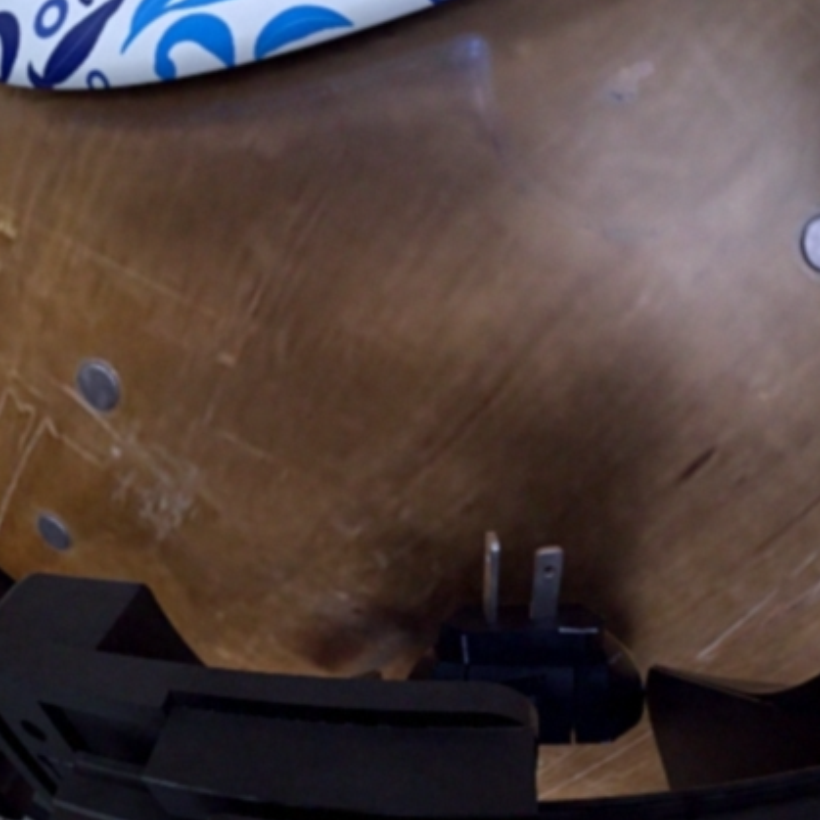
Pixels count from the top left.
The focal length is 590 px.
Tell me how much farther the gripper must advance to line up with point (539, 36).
About 1.2 cm.

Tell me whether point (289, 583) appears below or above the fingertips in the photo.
Above.

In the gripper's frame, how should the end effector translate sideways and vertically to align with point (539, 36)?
0.1 cm right, then 15.7 cm up.

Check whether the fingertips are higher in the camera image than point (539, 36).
No.

